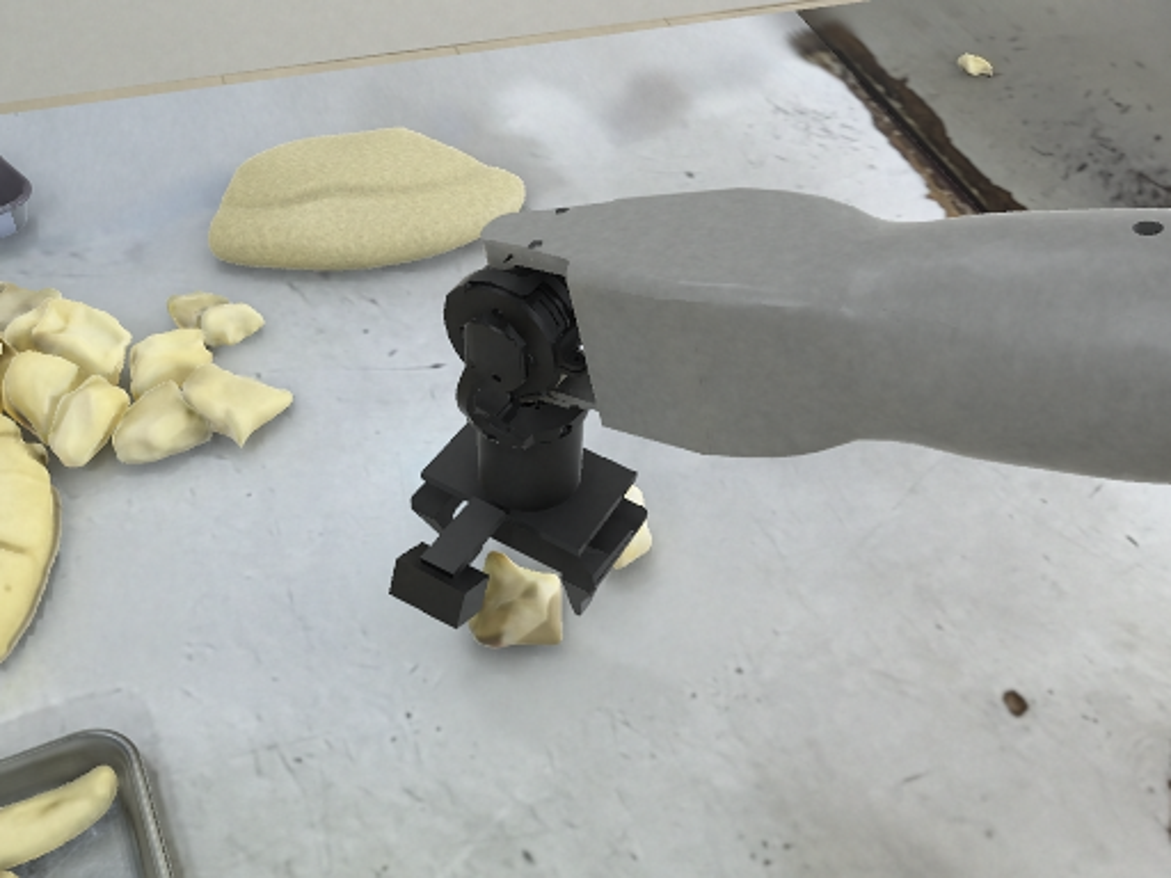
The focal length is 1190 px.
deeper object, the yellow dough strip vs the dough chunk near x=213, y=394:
The dough chunk
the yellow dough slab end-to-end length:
26.4 cm
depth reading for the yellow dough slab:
97.6 cm
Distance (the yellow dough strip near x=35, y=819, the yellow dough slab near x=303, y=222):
52.4 cm
